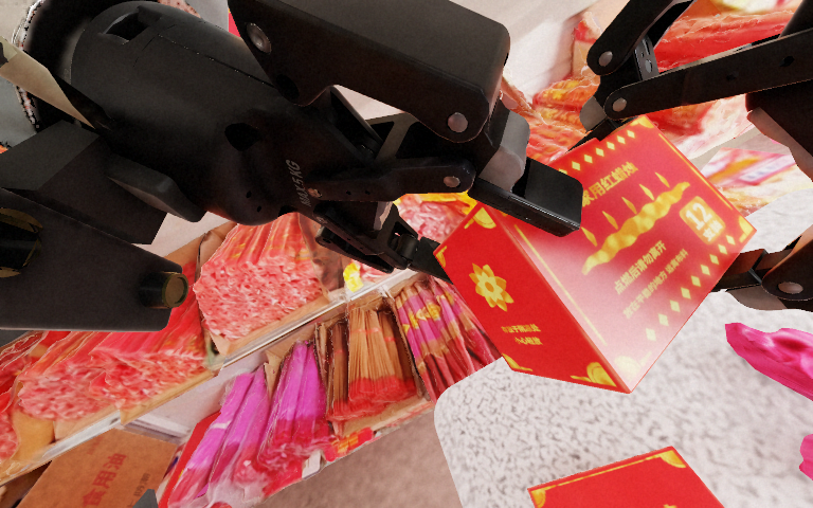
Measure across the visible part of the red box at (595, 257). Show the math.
Actual size ≈ 13.4 cm
Edges: (499, 351), (692, 164)
Size in pixels = √((692 − 499)² + (351 − 164)²) = 269 px
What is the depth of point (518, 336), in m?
0.113
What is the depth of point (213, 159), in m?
0.082
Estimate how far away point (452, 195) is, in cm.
49.3
